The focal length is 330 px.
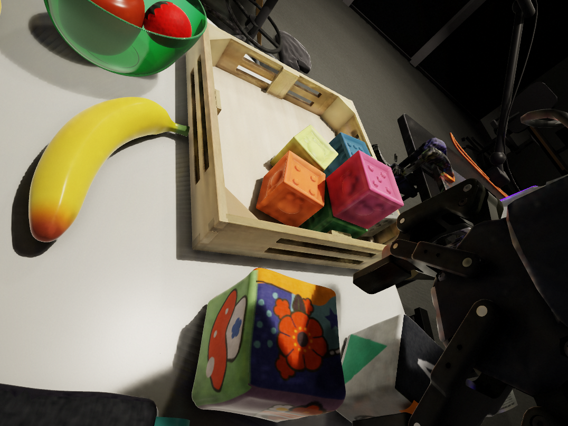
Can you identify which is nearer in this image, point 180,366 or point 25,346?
point 25,346

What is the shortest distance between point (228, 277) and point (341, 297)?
0.143 metres

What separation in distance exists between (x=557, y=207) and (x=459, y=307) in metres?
0.064

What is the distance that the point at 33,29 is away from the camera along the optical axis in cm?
31.7

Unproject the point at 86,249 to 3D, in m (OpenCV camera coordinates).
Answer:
(-0.144, 0.026, 0.245)

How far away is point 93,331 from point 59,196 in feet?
0.299

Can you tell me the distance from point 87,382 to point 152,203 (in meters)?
0.143

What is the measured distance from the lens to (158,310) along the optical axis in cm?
25.3

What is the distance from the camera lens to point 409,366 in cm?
26.7

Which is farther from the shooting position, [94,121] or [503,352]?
[94,121]

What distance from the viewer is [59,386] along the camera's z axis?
0.651 ft

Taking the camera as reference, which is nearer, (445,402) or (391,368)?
(445,402)

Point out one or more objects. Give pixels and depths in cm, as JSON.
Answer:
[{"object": "yellow banana", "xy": [105, 131], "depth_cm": 26.1}, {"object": "large colourful block", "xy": [257, 356], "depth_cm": 19.5}, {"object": "orange block", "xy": [288, 181], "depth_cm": 33.3}, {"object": "pink block", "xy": [361, 201], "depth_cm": 33.2}]

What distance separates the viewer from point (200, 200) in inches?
11.86

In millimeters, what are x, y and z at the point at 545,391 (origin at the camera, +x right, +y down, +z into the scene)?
(95, 65, 121)

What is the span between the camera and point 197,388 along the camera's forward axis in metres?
0.222

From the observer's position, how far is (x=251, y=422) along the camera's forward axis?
0.251 m

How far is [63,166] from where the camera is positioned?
227 millimetres
